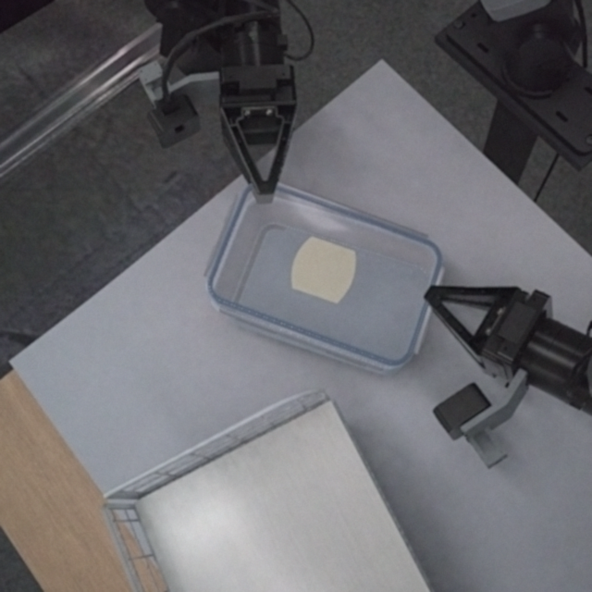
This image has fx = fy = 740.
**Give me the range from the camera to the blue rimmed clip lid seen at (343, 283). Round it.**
0.65 metres

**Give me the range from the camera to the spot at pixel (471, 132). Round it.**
1.45 metres

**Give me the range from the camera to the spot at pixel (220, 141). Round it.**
1.51 metres

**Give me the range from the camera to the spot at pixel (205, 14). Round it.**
0.64 metres

